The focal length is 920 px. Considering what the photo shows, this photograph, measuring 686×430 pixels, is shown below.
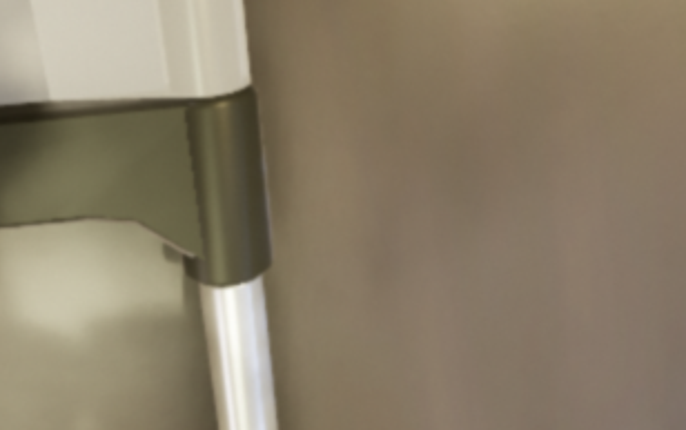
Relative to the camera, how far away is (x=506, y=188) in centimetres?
20.6

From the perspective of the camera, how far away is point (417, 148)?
7.87 inches

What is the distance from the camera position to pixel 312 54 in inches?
7.45

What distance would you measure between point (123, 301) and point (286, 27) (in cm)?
7.1

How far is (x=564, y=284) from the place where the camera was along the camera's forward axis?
218mm

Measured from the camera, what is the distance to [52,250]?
19.8 centimetres

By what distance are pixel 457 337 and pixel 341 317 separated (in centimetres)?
2.9

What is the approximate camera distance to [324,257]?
8.16 inches

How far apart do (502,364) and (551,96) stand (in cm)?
6.6

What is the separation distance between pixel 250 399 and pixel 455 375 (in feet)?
0.174

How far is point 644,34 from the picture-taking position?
0.196 metres

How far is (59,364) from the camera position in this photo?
0.687ft

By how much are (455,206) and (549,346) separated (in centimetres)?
4.5

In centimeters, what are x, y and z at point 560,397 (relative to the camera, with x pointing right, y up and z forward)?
(5.4, -4.6, 23.0)

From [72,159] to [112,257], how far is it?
0.113 feet

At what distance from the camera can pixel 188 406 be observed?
0.218m

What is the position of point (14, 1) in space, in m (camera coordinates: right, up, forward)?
(-0.060, 0.039, 0.169)

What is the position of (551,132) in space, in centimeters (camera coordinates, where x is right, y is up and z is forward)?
(4.4, 1.7, 20.2)
